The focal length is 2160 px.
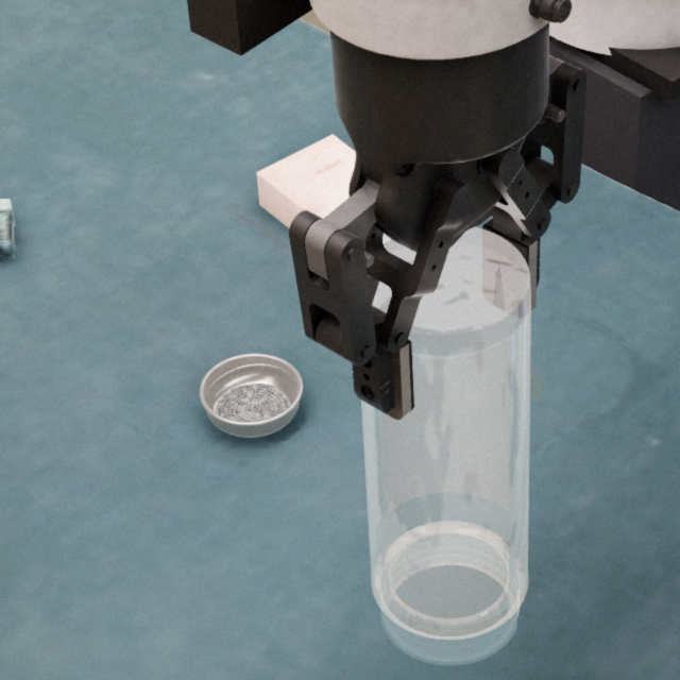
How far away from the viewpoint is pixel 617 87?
127.8cm

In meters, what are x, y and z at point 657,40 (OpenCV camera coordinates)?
(0.187, -0.176, 1.276)

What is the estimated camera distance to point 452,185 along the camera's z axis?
760 mm

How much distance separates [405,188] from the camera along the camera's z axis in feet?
2.454

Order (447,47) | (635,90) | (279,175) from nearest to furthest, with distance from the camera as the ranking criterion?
1. (447,47)
2. (279,175)
3. (635,90)

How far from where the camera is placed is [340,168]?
1.187 metres

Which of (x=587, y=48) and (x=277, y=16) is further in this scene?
(x=587, y=48)

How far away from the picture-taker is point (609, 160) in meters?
1.318

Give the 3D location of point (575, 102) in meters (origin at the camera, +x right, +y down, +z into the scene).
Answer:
(0.088, -0.089, 0.808)

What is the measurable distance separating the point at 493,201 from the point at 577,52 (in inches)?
20.83

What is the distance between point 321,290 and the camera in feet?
2.478

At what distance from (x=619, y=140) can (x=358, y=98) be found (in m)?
0.594

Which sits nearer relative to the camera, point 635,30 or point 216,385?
point 216,385

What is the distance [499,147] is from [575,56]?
582 millimetres

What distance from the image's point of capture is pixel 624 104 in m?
1.281

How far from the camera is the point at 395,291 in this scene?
0.777 metres

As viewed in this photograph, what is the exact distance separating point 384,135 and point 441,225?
0.046m

